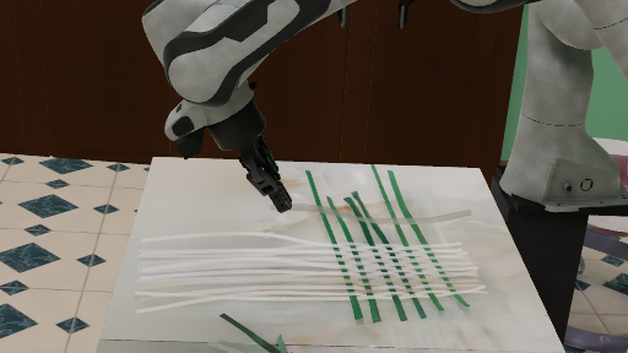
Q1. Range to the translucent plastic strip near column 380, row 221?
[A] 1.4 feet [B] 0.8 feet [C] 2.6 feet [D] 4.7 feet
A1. D

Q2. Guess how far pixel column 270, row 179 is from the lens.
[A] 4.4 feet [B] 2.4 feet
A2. A

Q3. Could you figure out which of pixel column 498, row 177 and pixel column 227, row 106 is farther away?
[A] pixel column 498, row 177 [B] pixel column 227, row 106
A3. A

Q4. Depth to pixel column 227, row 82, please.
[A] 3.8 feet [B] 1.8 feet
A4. A

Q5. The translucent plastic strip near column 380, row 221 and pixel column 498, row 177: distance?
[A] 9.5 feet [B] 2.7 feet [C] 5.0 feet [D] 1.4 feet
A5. D

